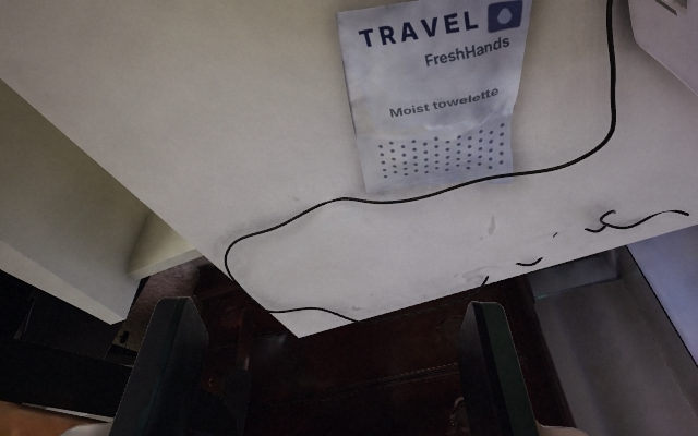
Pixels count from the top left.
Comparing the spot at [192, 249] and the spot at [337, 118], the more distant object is the spot at [192, 249].
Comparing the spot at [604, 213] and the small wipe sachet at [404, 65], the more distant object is the spot at [604, 213].
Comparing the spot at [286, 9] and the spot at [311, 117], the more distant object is the spot at [311, 117].
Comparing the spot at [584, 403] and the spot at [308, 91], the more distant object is the spot at [584, 403].
